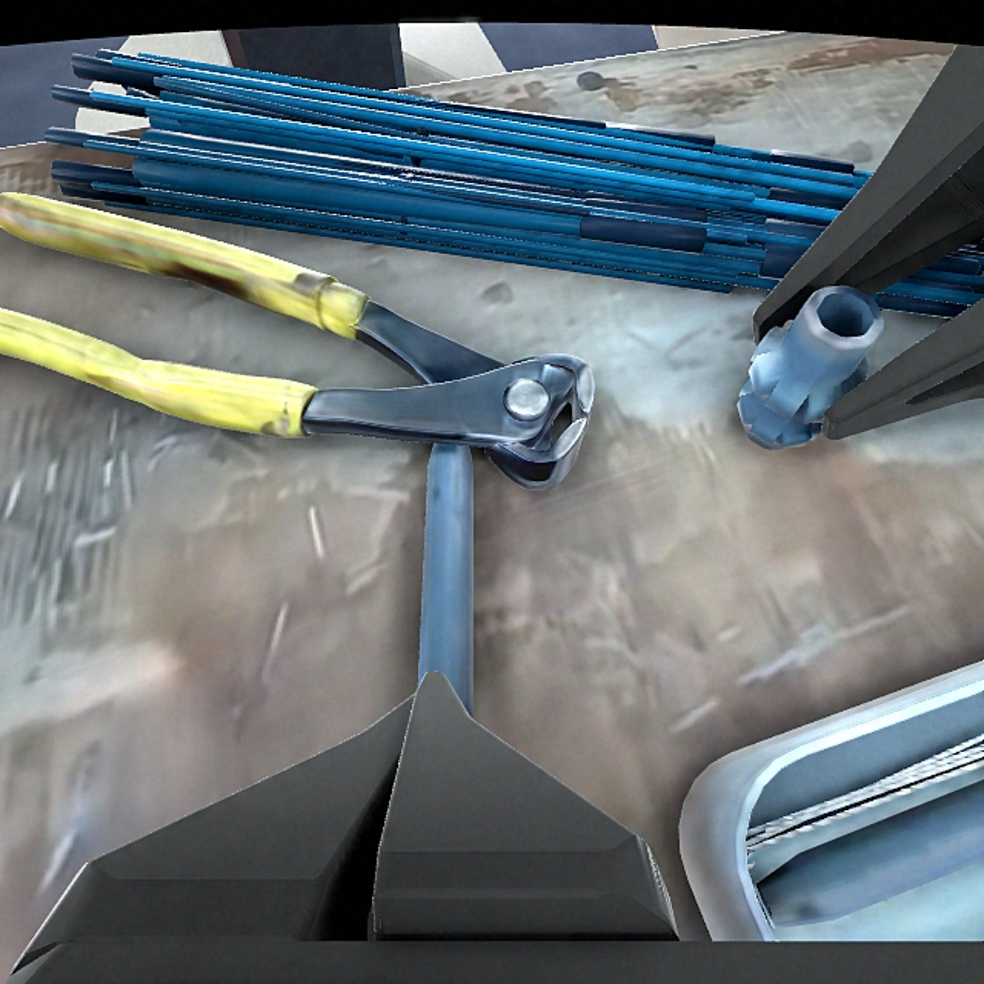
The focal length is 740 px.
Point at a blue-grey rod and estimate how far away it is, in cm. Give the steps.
Location: (437, 600)
Edges: (423, 581), (473, 581)
Apparent size = 473 - 423 = 50 px
Physical size ≈ 1.0 cm
Depth = focal length * physical size / apparent size = 740 * 1.0 / 50 = 14.8 cm
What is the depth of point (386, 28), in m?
0.525
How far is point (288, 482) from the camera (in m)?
0.173
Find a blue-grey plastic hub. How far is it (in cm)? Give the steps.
Location: (794, 369)
Edges: (748, 436), (868, 295)
Apparent size = sqrt((868 - 748)^2 + (436 - 295)^2) = 185 px
Physical size ≈ 4.0 cm
Depth = focal length * physical size / apparent size = 740 * 4.0 / 185 = 16.0 cm
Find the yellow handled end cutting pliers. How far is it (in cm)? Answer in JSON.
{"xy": [518, 428], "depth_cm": 16.2}
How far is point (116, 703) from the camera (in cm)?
15.2
